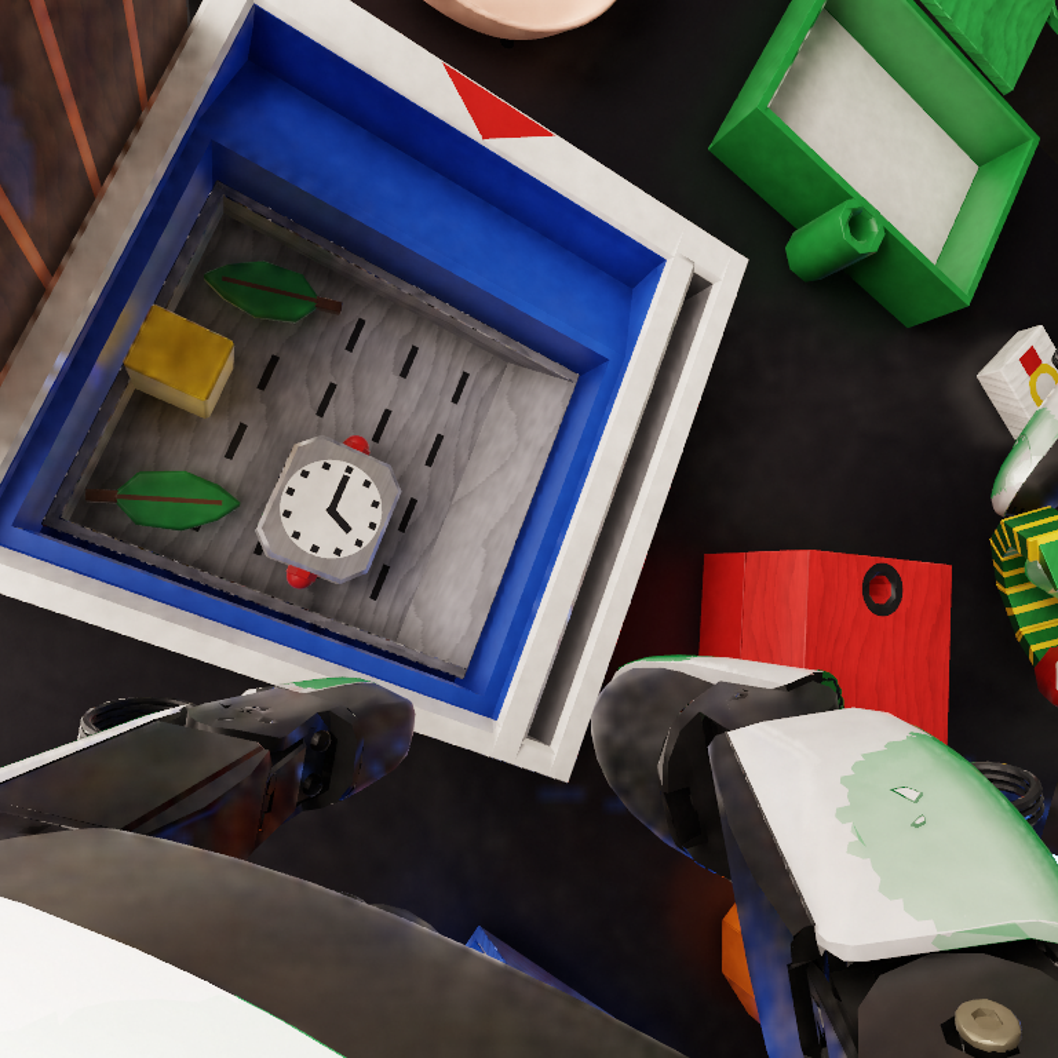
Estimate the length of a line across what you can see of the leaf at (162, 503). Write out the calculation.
Actual size: about 1.4 cm
Edges: (162, 471), (162, 528)
Size in the image = 528 - 471 = 57 px
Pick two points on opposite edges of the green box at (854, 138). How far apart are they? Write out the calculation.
Actual size: about 11.3 cm
Edges: (748, 78), (1004, 222)
Size in the image = sqrt((1004 - 748)^2 + (222 - 78)^2) = 294 px
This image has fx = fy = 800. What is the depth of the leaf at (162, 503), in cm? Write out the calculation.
Distance = focal length * actual size / size in the image = 800 * 1.4 / 57 = 19.6 cm
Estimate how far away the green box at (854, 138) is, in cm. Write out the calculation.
Distance = focal length * actual size / size in the image = 800 * 11.3 / 294 = 30.7 cm
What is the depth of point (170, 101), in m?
0.176
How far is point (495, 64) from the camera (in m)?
0.258
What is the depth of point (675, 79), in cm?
28.4
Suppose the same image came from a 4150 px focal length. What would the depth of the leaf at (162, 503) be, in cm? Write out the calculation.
Distance = focal length * actual size / size in the image = 4150 * 1.4 / 57 = 101.9 cm
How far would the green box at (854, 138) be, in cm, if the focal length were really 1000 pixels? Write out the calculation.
Distance = focal length * actual size / size in the image = 1000 * 11.3 / 294 = 38.4 cm
